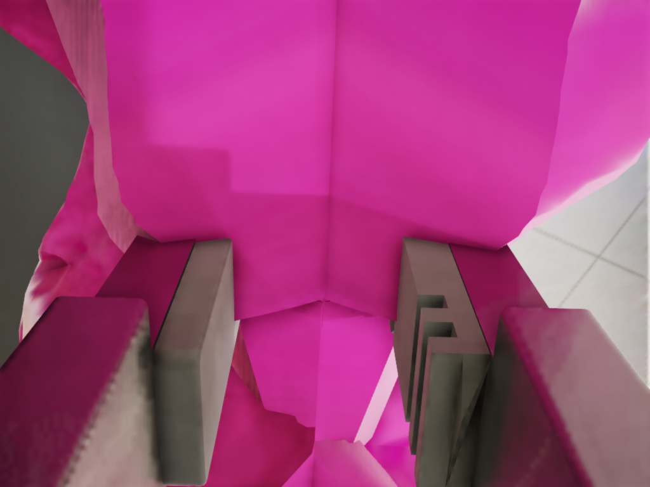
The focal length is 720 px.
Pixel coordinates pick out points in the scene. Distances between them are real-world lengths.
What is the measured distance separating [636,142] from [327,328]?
3.4cm

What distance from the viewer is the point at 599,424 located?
35mm

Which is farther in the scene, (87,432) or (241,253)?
(241,253)

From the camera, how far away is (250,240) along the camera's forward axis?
0.211 ft

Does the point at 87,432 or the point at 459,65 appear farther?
the point at 459,65

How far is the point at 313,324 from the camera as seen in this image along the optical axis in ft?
0.239

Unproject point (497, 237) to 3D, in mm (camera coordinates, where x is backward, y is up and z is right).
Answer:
(-61, 1, 15)

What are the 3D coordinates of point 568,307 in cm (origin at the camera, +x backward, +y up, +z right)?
(-171.9, -15.4, 58.2)

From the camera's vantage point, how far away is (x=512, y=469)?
4.1 centimetres

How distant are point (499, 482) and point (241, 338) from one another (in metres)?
0.039

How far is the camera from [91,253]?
0.367 ft

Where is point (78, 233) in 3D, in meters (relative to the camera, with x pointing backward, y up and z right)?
(-0.115, 0.002, -0.039)

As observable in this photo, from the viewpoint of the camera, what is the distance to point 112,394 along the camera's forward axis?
3.7 cm

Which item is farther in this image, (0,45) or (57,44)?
(0,45)

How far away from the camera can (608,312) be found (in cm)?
175.3

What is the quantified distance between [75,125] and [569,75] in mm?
180

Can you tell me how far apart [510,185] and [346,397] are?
0.032 metres

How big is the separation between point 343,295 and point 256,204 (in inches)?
0.50

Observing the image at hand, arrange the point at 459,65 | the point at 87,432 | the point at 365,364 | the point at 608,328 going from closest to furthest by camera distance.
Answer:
the point at 87,432 → the point at 459,65 → the point at 365,364 → the point at 608,328

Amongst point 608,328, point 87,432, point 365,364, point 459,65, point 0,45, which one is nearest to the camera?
point 87,432

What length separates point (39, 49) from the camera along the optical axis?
8.9 cm

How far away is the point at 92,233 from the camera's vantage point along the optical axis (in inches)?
4.45
